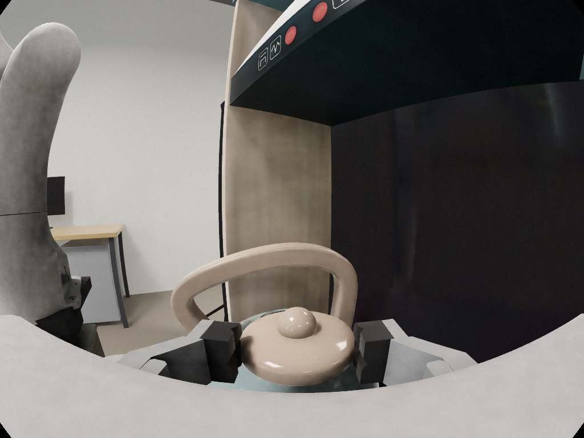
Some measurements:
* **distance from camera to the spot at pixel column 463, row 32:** 7.1 centimetres.
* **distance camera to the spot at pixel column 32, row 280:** 17.8 centimetres.
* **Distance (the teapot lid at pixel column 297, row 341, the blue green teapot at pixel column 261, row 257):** 5.9 centimetres.
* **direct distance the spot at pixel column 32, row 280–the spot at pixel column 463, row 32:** 45.6 centimetres.
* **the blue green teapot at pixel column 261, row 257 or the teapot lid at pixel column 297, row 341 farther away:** The blue green teapot.
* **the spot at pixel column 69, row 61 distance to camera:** 16.1 centimetres.
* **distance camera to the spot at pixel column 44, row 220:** 21.5 centimetres.
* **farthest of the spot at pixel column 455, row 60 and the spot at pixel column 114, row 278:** The spot at pixel column 114, row 278.
